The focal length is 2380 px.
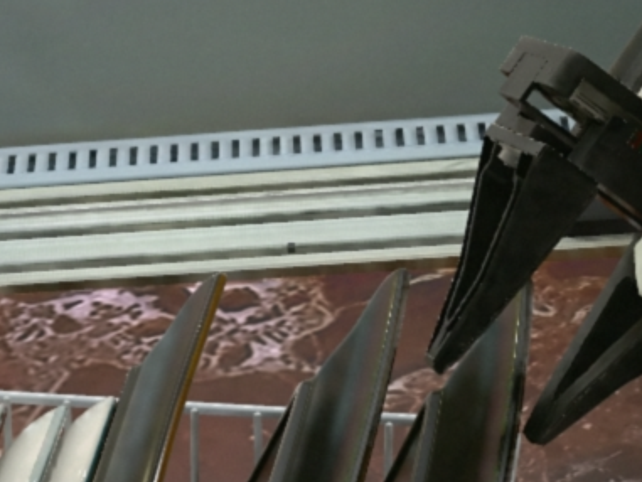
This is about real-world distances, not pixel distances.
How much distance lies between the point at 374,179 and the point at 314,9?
19.8 centimetres

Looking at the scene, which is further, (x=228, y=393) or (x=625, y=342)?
(x=228, y=393)

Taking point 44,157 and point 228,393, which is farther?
point 44,157

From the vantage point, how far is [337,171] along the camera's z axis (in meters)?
1.260

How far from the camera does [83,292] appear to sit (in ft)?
3.886

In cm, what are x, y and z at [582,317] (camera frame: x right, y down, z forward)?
(12.4, 3.7, 114.1)

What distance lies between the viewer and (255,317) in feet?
3.797

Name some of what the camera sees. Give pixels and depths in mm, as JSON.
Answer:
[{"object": "white wire dish rack", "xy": [66, 400], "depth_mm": 926}]

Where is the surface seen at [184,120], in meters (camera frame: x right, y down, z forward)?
(-0.076, -0.067, 1.328)

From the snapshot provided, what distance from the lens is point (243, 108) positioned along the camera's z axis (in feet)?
4.379

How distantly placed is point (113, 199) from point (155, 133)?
70 mm

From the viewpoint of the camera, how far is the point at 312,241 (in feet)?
3.960

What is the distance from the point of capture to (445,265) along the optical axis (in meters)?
1.192

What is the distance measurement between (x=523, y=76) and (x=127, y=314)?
0.471 m

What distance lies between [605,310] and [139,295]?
45.3 cm

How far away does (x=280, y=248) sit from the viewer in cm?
120.7

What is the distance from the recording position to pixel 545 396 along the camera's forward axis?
75.7 centimetres
